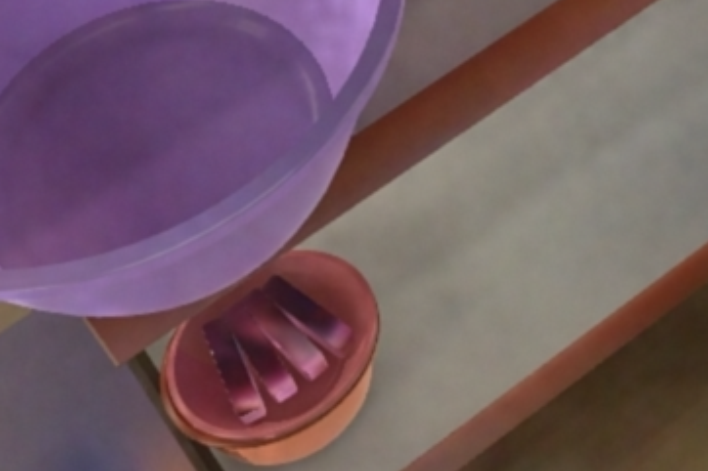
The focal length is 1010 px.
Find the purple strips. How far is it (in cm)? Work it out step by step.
Pixel: (288, 315)
Endpoints: (221, 378), (321, 307)
Span in pixels = sqrt((321 - 221)^2 + (378 - 307)^2) = 123 px
Physical span ≈ 11.2 cm
Distance from the camera = focal length * physical span / span in pixels = 1010 * 11.2 / 123 = 92.0 cm
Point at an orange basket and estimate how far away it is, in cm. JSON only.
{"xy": [292, 450], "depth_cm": 95.5}
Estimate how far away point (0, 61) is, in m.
0.61
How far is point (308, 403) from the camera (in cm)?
97.0
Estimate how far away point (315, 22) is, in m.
0.57
